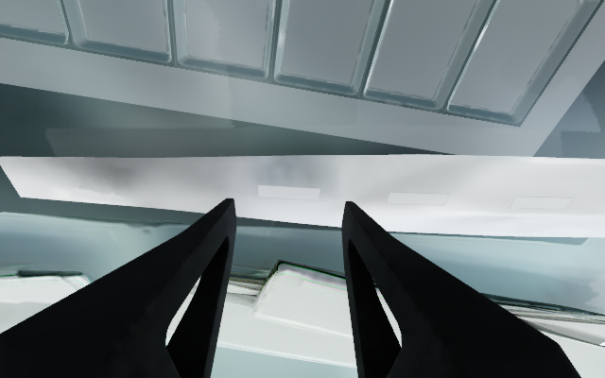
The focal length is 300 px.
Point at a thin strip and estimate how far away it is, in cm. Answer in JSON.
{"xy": [433, 201], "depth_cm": 12.8}
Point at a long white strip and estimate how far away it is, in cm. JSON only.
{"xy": [579, 180], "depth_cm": 12.4}
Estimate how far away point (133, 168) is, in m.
0.118
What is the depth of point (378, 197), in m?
0.127
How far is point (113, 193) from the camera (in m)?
0.126
